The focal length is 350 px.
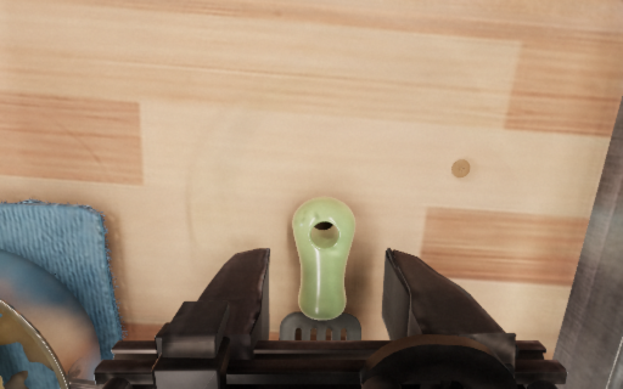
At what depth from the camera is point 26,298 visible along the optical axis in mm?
118

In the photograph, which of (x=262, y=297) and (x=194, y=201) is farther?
(x=194, y=201)

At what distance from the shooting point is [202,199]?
0.14 metres

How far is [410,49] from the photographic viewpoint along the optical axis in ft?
0.40

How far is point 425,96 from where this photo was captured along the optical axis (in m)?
0.13

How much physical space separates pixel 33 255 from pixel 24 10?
8.7cm

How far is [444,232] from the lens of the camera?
139 mm

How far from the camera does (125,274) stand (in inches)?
5.59

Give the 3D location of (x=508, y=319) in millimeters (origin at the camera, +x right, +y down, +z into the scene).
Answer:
(83, 53, 148)

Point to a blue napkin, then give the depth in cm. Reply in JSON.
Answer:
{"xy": [83, 252], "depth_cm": 13.3}

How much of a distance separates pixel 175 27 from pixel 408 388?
12.8cm

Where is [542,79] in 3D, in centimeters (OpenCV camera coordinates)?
(8.2, -4.1, 12.4)

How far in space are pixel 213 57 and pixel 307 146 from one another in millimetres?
45

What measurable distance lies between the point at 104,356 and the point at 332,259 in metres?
0.11

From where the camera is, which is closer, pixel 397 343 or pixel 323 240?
pixel 397 343

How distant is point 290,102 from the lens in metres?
0.13

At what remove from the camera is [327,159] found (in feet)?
0.43
